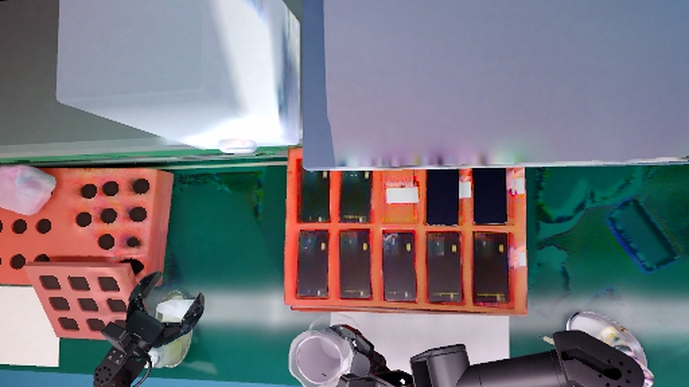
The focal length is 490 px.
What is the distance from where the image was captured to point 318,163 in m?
0.715

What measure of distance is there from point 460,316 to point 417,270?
0.623 feet

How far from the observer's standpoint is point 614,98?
24.91 inches

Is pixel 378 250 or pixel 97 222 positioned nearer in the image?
pixel 378 250

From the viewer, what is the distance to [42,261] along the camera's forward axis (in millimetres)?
1388

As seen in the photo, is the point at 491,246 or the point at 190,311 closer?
the point at 190,311

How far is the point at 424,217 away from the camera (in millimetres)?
1182

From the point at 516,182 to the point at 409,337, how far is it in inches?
18.49

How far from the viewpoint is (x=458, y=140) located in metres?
0.673

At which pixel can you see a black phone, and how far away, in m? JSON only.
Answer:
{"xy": [487, 190], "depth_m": 1.147}

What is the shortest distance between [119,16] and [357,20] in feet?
1.066

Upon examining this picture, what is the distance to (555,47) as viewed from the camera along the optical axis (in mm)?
654

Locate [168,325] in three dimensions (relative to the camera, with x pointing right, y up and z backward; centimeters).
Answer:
(-36.5, -27.6, -103.0)

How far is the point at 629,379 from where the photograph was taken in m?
0.715

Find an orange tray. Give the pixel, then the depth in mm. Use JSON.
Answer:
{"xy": [396, 190], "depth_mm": 1197}

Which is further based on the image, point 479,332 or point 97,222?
point 97,222

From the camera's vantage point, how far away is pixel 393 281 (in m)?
1.165

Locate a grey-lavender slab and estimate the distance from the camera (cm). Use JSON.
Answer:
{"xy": [318, 120], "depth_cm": 72.1}

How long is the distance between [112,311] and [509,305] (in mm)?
1034

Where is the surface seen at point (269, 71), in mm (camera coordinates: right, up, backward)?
(-105, 171, -695)
